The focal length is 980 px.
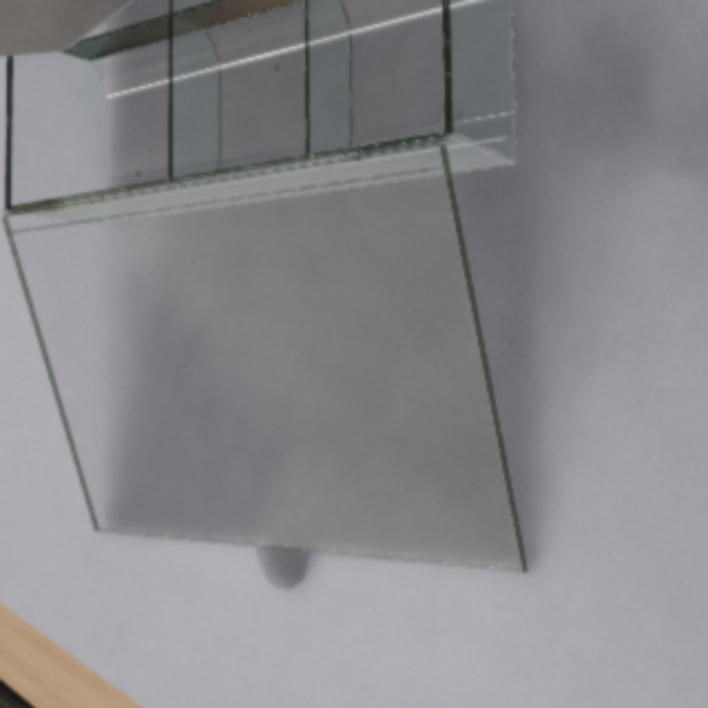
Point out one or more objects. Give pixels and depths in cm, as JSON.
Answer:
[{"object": "clear divided box", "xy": [178, 193], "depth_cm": 29.6}]

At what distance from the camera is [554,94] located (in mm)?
271

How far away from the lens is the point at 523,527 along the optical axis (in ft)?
0.903

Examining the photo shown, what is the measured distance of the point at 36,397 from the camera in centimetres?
40.1

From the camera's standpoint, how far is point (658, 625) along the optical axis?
0.253m
